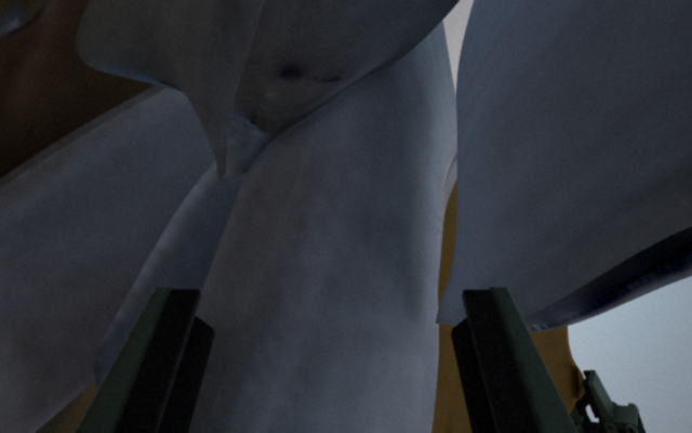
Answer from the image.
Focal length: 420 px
Is the spot at pixel (294, 200) or is the spot at pixel (1, 192) the farther one from the camera? the spot at pixel (1, 192)
Is the spot at pixel (593, 147) or is the spot at pixel (551, 406) the farther one from the camera? the spot at pixel (593, 147)
Is the spot at pixel (193, 224) or is the spot at pixel (319, 298) the farther one from the camera? the spot at pixel (193, 224)
Kindly provide the distance between the spot at pixel (604, 84) and the spot at pixel (1, 192). (in metres) 0.32 meters
Camera-to-spot at pixel (604, 84) range (metres)? 0.15 meters
